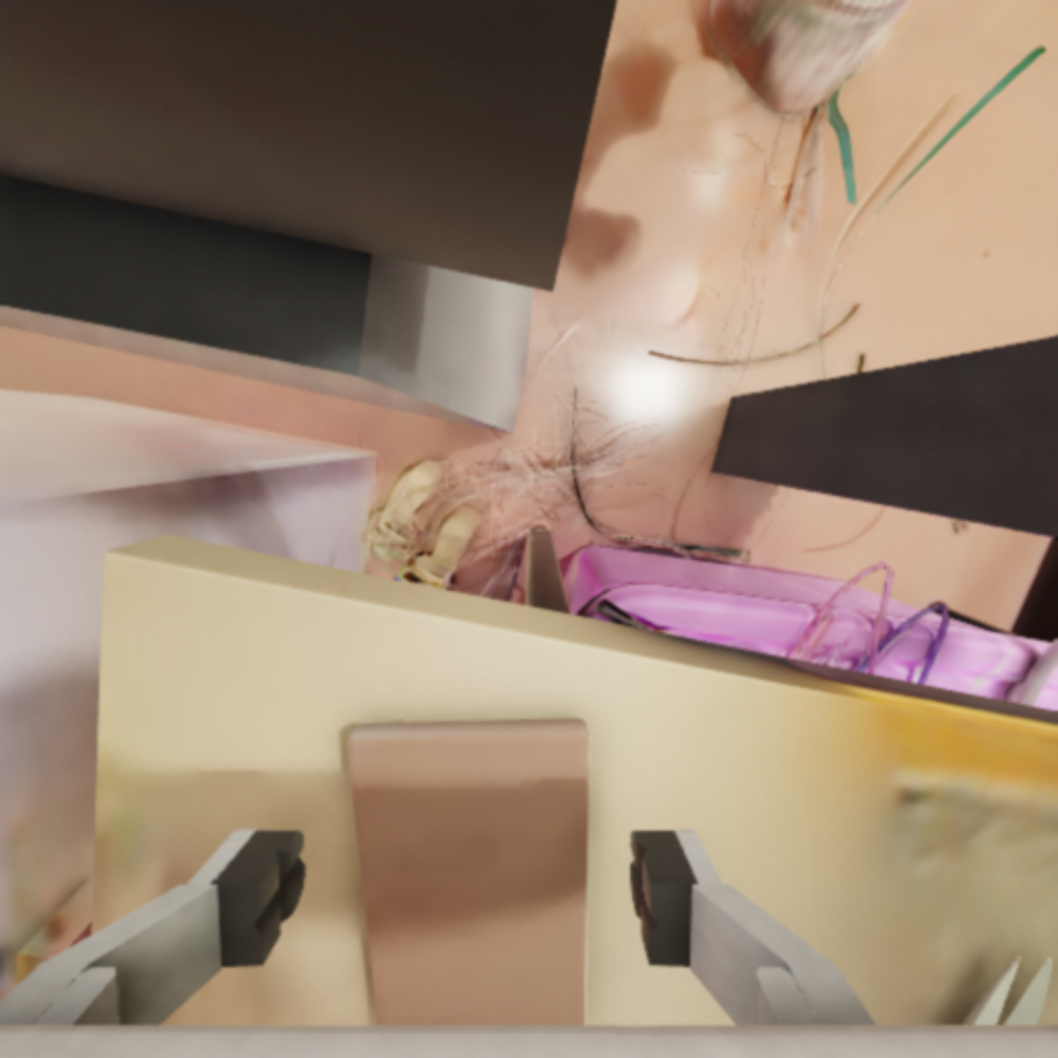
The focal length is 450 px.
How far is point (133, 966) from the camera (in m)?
0.078
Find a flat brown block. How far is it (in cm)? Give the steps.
Pixel: (486, 829)
Endpoints: (362, 870), (588, 870)
Size in pixels = 588 - 362 = 226 px
Physical size: about 7.0 cm
Distance = focal length * physical size / size in pixels = 450 * 7.0 / 226 = 13.9 cm
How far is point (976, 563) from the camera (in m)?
0.904
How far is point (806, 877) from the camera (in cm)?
15.3
